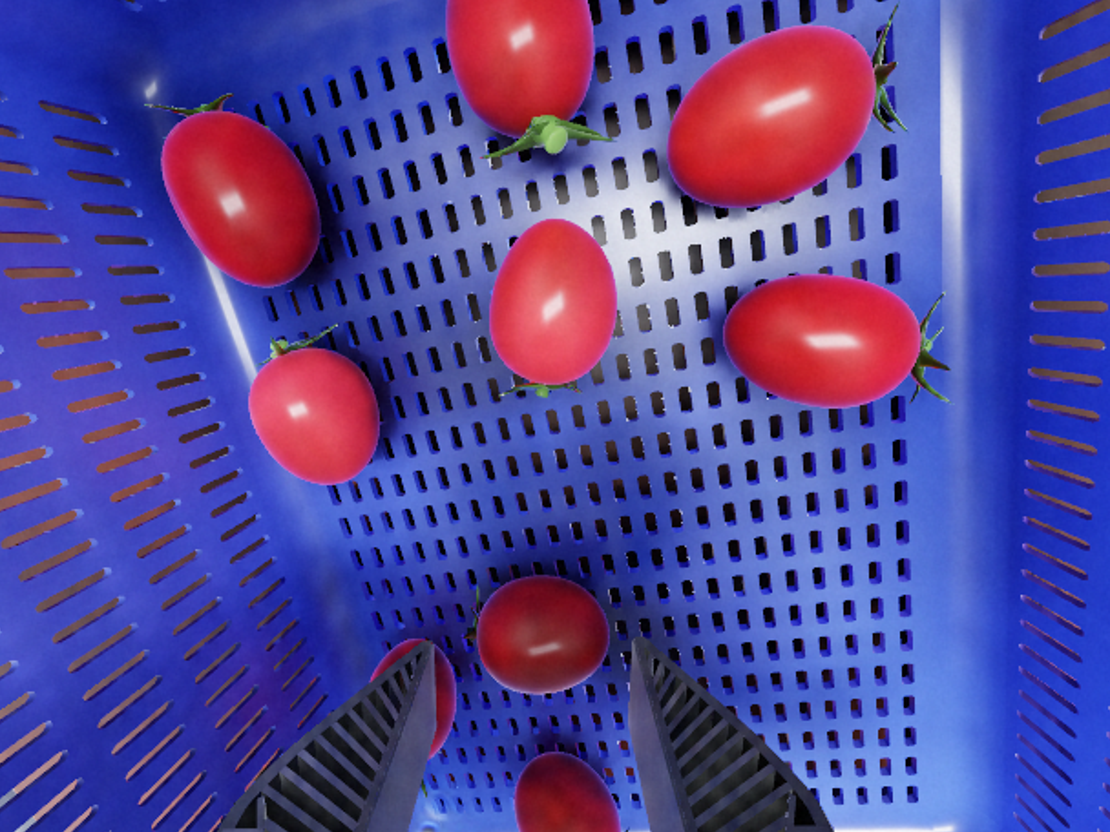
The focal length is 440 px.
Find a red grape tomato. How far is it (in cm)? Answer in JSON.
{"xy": [512, 641], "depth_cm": 11.2}
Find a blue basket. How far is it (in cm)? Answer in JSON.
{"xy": [1032, 801], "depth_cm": 11.9}
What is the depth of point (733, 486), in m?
0.12
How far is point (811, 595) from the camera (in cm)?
12.8
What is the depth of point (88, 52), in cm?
10.5
